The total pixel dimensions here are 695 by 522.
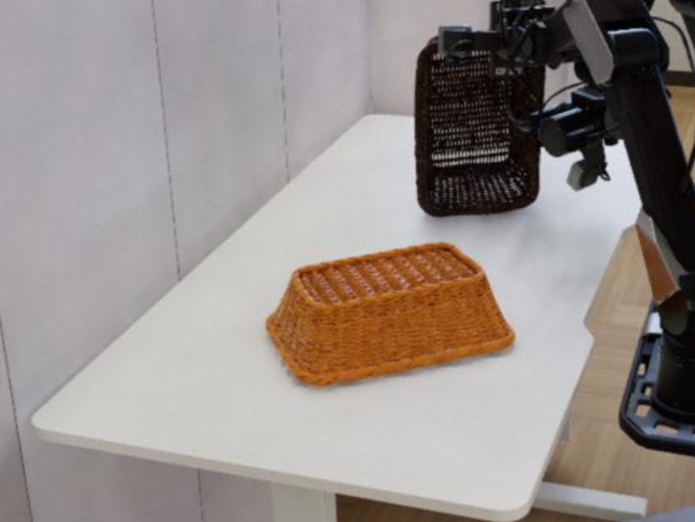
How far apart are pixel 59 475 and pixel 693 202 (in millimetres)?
850

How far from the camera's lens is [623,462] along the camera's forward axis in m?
2.755

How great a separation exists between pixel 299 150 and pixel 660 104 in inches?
35.31

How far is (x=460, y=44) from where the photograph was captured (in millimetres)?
1801

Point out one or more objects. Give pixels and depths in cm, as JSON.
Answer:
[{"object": "dark brown basket", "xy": [518, 145], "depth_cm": 208.1}, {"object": "orange brown basket", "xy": [374, 280], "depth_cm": 166.5}]

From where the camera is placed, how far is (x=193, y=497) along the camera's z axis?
6.665 feet

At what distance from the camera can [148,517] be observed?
1.902m

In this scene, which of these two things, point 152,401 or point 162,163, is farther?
point 162,163

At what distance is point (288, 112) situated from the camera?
2.205 m

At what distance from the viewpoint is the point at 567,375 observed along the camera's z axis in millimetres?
1594

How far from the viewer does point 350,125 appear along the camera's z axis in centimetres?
247.7

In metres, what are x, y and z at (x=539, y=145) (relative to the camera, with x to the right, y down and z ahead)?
(0.283, -0.171, 1.914)

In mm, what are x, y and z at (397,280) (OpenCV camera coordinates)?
(64, 25, 1660)

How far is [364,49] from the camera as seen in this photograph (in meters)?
2.494

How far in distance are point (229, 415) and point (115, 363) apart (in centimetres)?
20.9

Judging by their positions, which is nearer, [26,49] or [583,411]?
[26,49]

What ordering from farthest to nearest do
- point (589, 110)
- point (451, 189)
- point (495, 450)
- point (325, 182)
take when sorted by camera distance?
1. point (325, 182)
2. point (451, 189)
3. point (589, 110)
4. point (495, 450)

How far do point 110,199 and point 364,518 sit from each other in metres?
1.147
